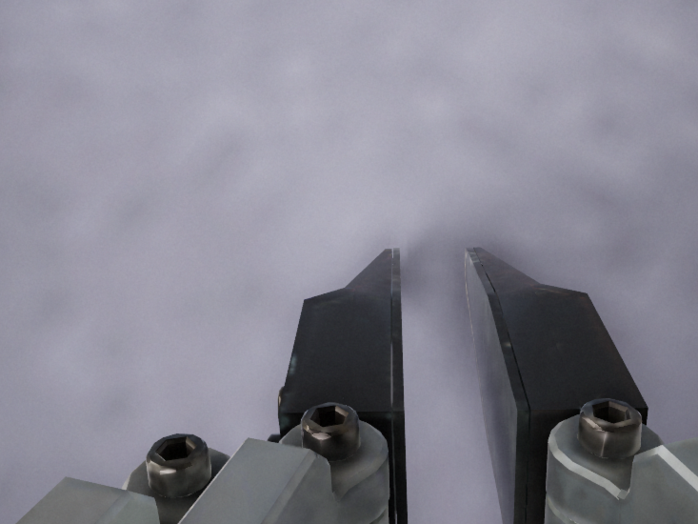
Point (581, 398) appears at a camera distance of 79 mm.
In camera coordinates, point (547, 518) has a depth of 73 mm.
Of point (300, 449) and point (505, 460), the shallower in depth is point (300, 449).
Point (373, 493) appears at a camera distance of 69 mm.
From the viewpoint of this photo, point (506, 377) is 85 mm away.
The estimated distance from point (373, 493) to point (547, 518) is 17 mm.
